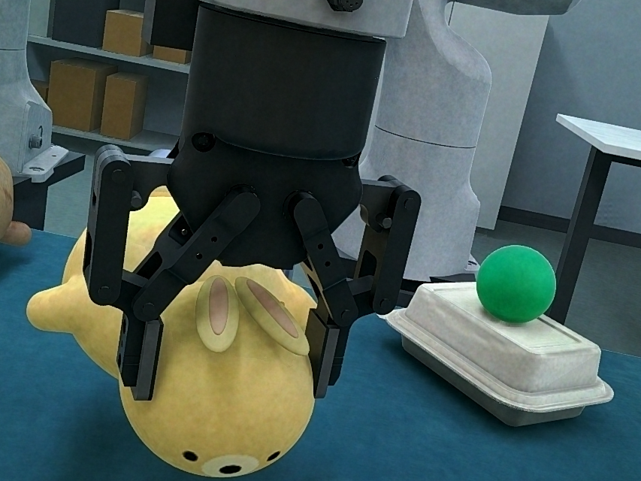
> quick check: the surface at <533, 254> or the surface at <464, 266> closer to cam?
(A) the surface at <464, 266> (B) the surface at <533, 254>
(B) the surface at <533, 254>
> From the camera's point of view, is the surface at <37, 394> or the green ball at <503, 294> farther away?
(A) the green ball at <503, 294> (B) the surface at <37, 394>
(A) the green ball at <503, 294>
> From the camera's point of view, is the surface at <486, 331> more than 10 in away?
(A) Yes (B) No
(A) Yes
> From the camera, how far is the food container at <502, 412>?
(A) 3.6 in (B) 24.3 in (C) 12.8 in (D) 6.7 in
(B) 24.3 in
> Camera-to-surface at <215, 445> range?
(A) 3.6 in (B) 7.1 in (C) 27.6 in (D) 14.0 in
(D) 14.0 in
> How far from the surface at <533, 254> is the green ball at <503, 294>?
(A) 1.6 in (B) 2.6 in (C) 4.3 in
(A) 1.6 in
